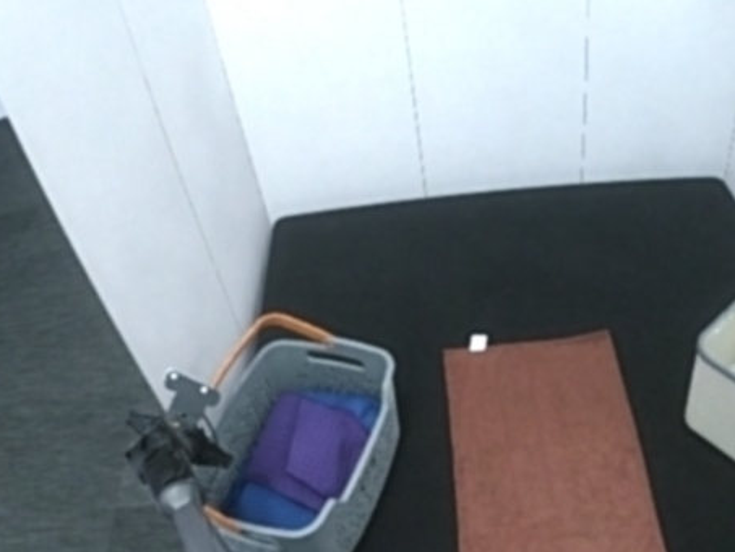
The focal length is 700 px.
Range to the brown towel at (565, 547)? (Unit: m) 1.03
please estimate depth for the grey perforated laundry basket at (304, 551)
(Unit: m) 0.97
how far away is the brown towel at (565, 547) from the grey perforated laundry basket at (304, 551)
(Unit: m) 0.42
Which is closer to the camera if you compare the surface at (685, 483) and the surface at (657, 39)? surface at (685, 483)
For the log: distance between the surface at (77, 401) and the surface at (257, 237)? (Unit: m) 1.26
